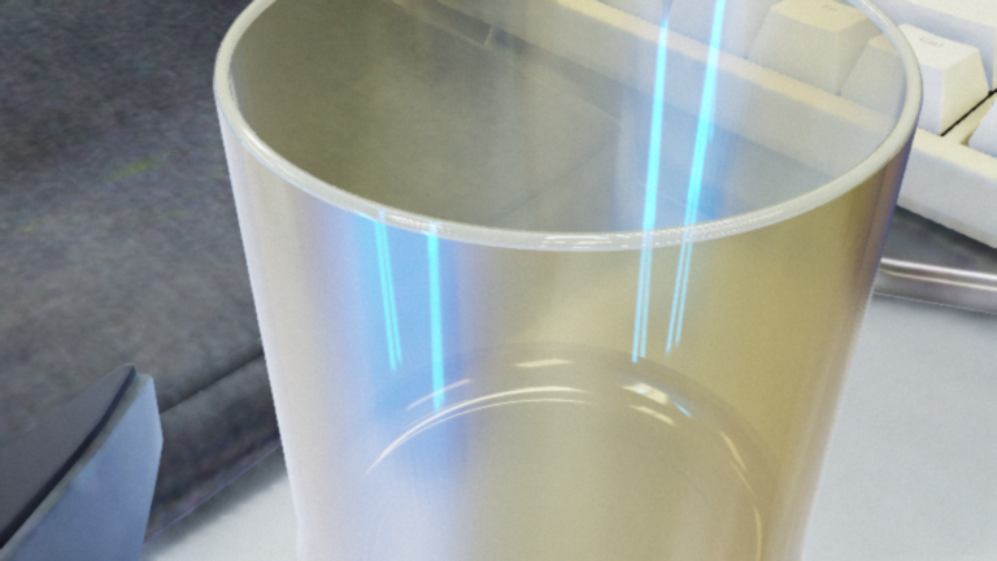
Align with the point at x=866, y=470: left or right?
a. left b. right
b.
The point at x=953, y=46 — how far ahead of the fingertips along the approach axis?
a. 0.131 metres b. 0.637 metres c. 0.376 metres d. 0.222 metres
a.
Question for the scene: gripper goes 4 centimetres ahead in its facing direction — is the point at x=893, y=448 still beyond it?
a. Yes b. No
a.
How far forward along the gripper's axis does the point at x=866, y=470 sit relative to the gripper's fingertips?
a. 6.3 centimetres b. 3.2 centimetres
a.
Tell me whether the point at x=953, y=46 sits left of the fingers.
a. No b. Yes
a.
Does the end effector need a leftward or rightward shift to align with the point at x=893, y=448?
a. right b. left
a.
